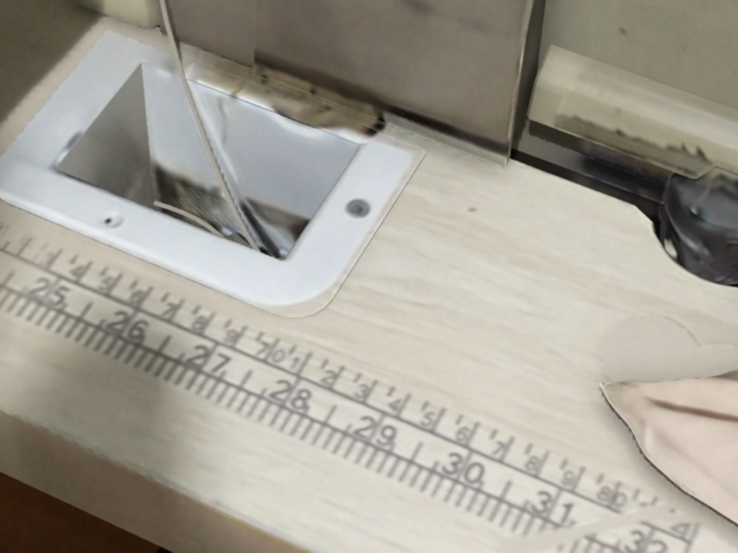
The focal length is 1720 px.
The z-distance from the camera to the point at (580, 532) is 17.2in.
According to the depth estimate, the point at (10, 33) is 21.3in from the camera.
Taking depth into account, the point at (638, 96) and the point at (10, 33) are 7.8in apart.
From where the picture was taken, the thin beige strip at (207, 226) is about 22.1in away.
